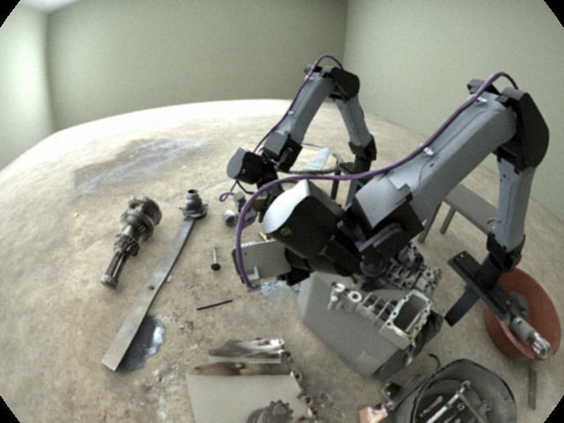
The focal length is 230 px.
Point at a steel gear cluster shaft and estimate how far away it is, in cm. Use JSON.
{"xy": [143, 218], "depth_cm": 83.0}
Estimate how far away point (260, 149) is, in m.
1.150
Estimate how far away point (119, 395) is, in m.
0.373
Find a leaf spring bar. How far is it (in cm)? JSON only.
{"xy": [125, 333], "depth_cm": 52.8}
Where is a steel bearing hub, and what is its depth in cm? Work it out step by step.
Pixel: (200, 211)
Opposite edges: (185, 196), (202, 218)
Span in pixels = √((202 - 185)² + (218 - 196)²) = 28 px
Real span ≈ 12.8 cm
Depth = focal length · real span / span in pixels = 230 · 12.8 / 28 = 105.1 cm
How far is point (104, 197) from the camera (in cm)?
116.4
